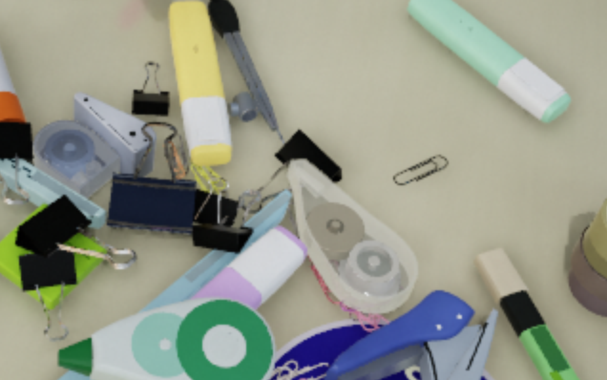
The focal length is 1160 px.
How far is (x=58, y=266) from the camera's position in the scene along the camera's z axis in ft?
1.763

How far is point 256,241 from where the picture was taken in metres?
0.564

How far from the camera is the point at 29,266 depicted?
1.752 feet

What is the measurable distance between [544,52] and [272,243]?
236 mm

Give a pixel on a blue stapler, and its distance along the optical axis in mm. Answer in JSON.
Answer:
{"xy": [462, 350], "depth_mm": 540}

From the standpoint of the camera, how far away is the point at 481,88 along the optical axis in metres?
0.670

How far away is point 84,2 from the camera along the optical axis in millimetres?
664

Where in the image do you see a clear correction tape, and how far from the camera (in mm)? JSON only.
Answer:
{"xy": [384, 281], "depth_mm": 557}

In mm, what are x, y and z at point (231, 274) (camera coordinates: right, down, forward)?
(-34, 40, 548)

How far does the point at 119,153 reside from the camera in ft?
1.912

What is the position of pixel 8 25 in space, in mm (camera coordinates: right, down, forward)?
(-166, -92, 645)

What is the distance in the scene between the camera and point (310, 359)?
547mm

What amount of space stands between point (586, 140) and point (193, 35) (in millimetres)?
229

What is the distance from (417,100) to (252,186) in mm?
117

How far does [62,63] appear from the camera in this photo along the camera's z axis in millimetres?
634

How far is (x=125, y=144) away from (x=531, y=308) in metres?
0.215
